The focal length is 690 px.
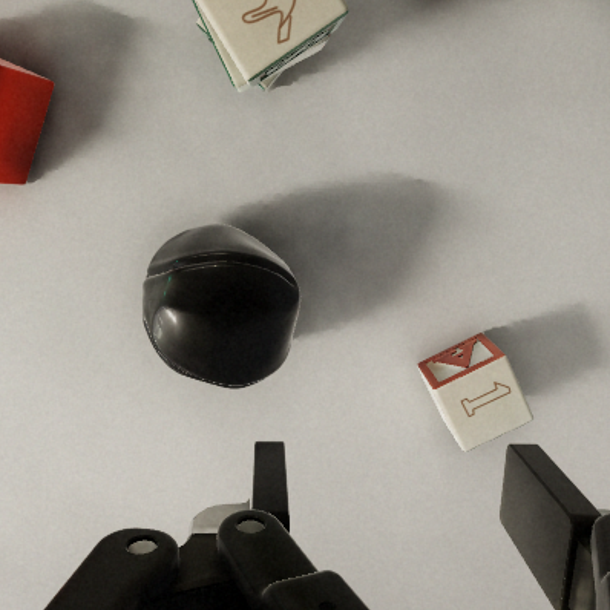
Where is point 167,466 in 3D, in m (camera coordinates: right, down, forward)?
(-0.060, 0.071, 0.295)

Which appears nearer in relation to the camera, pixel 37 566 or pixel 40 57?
pixel 40 57

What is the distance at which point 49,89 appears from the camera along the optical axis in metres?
0.25

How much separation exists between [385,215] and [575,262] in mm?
80

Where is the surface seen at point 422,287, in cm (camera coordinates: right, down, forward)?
(4.7, -0.7, 28.2)

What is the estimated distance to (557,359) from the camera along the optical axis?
0.29 metres

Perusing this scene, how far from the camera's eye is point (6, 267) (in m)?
0.27

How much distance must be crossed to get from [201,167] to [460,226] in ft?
0.34

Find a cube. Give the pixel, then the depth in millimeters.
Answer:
(497, 397), 263 millimeters

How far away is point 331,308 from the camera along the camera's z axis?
0.925 ft

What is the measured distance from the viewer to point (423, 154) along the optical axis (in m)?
0.27

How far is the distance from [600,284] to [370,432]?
0.11m

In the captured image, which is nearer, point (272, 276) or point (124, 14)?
point (272, 276)

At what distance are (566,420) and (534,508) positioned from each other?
0.546 feet

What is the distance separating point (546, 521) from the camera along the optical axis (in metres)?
0.14

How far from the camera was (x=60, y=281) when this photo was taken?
0.27 metres

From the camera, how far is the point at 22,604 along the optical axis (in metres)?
0.31

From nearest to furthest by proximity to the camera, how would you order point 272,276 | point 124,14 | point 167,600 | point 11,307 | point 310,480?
1. point 167,600
2. point 272,276
3. point 124,14
4. point 11,307
5. point 310,480
